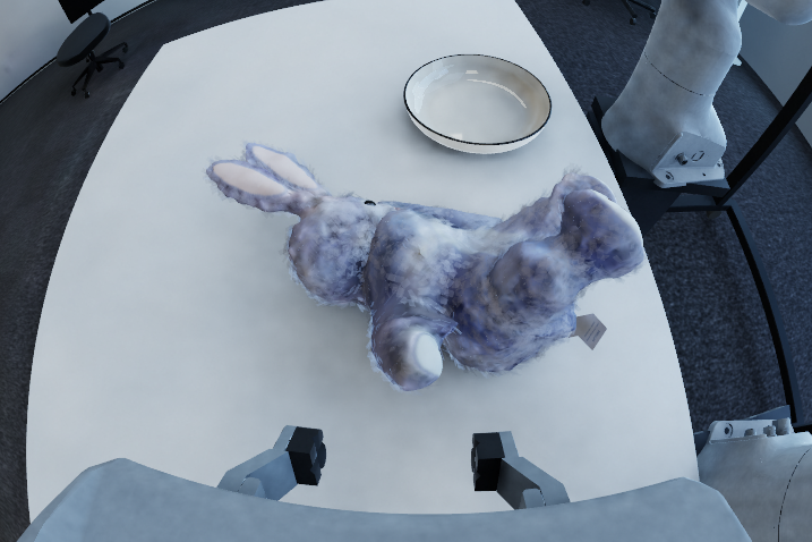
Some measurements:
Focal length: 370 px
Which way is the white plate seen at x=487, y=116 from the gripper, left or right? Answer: Right.
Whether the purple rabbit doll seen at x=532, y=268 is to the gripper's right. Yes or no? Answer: Yes.
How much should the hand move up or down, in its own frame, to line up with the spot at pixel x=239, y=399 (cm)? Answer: 9.0 centimetres down.
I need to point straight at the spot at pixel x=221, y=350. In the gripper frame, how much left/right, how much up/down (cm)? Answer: 18.7 centimetres to the left; 5.6 centimetres down.
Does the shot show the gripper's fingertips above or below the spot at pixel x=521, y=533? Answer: Above.
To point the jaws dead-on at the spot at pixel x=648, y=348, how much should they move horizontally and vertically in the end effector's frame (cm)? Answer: 22.4 centimetres to the right; 5.3 centimetres down.
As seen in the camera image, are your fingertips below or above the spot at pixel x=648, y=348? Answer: Below.
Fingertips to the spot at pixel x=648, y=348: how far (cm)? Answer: 28.4 centimetres.
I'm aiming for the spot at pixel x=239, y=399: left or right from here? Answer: Left.
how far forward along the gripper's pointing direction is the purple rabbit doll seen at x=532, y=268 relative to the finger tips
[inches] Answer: 3.1 inches.
